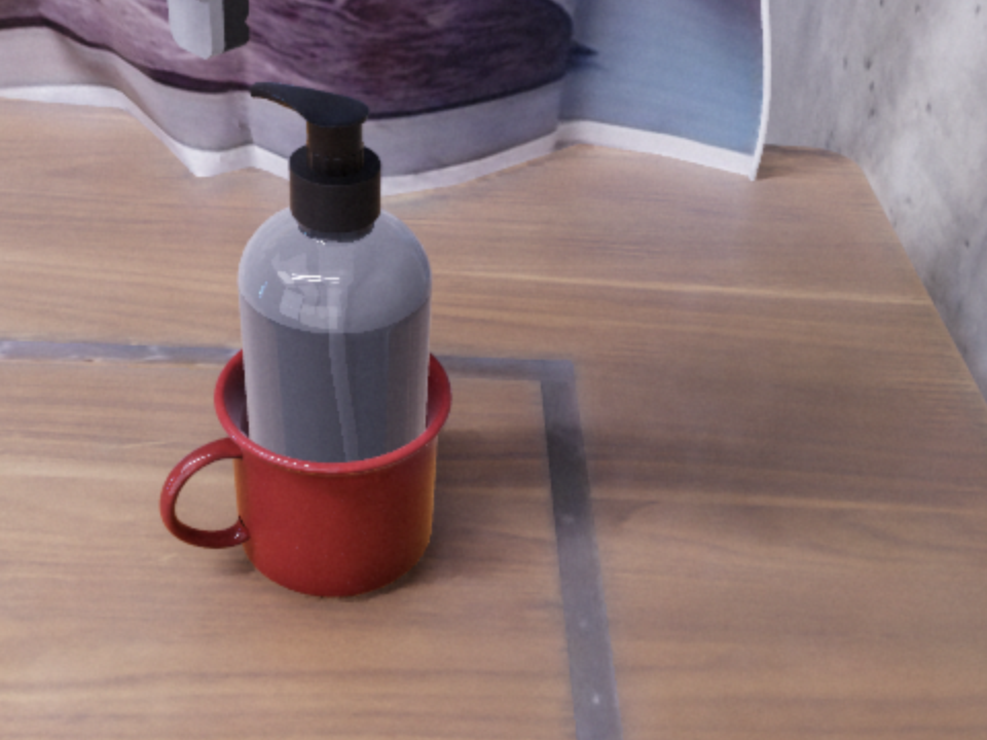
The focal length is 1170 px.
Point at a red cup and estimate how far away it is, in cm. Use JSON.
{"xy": [379, 519], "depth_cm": 45.5}
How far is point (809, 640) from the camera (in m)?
0.487
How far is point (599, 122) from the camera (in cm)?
77.4
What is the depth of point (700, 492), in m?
0.548
